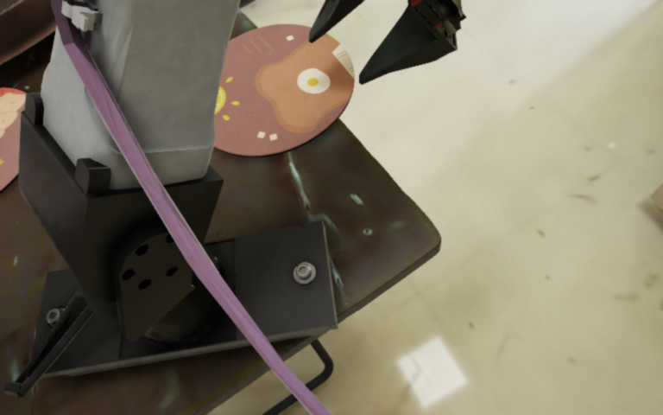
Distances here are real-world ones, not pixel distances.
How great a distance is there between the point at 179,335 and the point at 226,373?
0.154 ft

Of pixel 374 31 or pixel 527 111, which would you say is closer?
pixel 527 111

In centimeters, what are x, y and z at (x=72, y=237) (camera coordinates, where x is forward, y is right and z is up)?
(18.3, -10.5, -1.2)

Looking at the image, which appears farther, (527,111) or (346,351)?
(527,111)

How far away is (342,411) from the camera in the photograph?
93.8cm

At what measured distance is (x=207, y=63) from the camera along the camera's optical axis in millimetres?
180

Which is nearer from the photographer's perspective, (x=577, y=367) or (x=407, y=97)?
(x=577, y=367)

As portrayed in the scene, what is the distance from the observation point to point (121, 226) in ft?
0.611

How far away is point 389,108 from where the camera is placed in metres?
1.279

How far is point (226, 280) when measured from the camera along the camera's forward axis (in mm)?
308

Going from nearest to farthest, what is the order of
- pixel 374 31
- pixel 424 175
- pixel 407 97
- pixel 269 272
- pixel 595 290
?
pixel 269 272, pixel 595 290, pixel 424 175, pixel 407 97, pixel 374 31

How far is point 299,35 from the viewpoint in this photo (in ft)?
1.460

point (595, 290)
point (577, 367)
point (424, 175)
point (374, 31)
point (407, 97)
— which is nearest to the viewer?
point (577, 367)

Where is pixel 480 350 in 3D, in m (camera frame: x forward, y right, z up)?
(0.946, 0.312, -0.300)

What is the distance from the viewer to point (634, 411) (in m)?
0.851

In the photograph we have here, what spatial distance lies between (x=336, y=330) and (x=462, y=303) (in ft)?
0.940

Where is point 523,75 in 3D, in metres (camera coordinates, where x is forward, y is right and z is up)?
(1.250, 0.532, 0.365)

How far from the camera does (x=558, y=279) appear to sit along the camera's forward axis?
3.230ft

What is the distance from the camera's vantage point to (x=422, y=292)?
1.023m

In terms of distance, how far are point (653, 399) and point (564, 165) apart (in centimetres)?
53.0

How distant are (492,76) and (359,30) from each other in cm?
44.8

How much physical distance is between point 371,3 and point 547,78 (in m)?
0.615

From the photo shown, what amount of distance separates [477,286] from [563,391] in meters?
0.255
